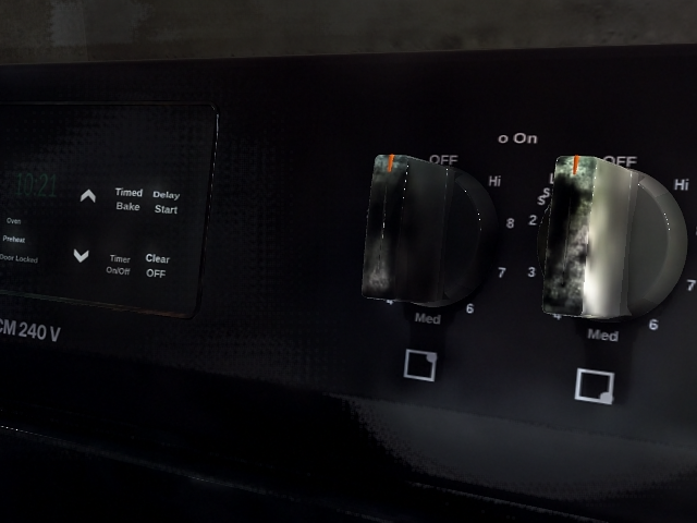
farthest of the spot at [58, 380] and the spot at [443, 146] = the spot at [58, 380]
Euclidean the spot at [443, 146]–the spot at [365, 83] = 5 cm
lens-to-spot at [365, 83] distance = 49 cm
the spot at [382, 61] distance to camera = 49 cm
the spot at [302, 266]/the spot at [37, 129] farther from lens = the spot at [37, 129]
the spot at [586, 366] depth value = 43 cm
